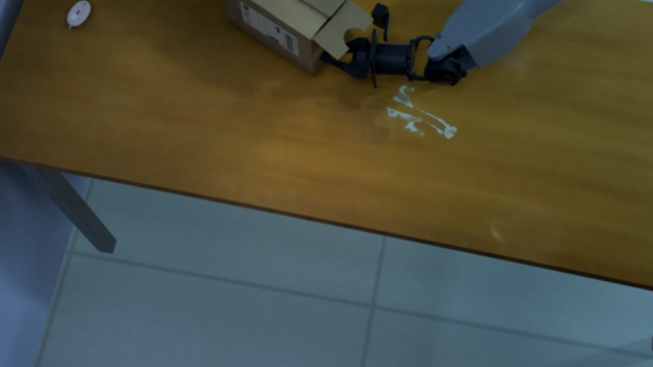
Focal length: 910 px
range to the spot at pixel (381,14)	163 cm
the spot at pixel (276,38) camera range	165 cm
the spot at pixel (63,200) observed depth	197 cm
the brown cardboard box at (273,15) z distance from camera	157 cm
